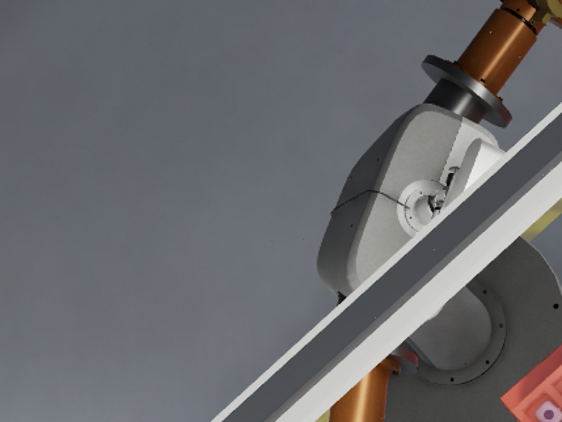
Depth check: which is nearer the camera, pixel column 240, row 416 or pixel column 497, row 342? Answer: It looks like pixel column 240, row 416 is nearer.
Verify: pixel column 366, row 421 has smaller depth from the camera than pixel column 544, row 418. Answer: yep
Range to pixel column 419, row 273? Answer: Approximately 1.38 m.
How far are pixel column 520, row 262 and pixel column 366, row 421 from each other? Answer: That's roughly 1.04 m.
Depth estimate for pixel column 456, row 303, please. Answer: Around 2.41 m.
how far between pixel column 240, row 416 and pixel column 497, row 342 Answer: Around 1.35 m, point to point.
